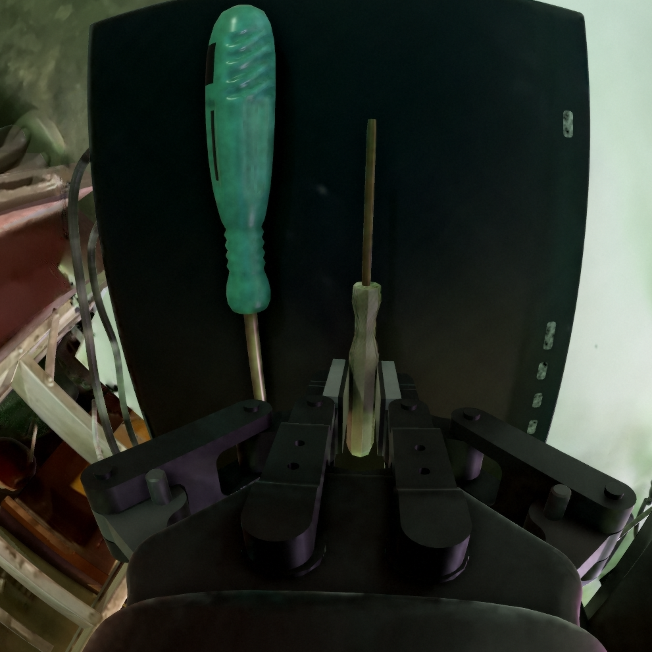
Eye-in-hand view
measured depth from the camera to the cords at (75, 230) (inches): 8.5
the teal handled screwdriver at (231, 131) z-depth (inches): 5.0
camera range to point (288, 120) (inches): 5.7
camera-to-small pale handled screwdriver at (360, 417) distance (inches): 6.2
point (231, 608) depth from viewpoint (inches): 1.1
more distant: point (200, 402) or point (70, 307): point (70, 307)
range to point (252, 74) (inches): 4.7
